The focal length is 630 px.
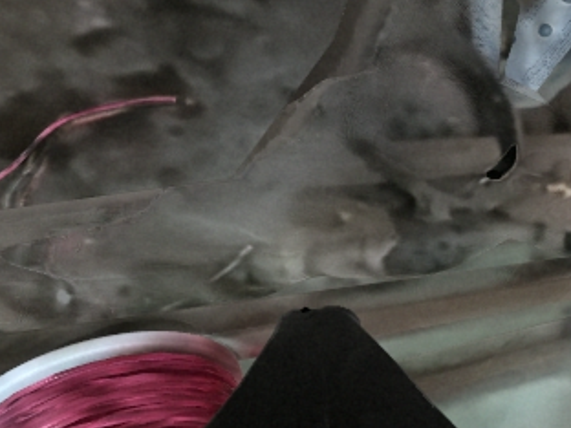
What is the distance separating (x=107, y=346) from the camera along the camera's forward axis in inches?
10.48

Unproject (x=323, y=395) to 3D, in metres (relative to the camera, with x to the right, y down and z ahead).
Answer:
(0.003, 0.013, 0.046)

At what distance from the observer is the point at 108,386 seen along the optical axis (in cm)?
25.9

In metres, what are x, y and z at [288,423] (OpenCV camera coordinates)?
(0.000, 0.014, 0.041)

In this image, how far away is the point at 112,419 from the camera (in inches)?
9.83

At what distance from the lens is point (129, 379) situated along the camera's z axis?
0.26m

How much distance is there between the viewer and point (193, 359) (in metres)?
0.29

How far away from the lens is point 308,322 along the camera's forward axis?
0.216ft

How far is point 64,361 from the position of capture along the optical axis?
26.1 centimetres

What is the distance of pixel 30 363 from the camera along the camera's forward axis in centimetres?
26.2

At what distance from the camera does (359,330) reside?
0.06 m
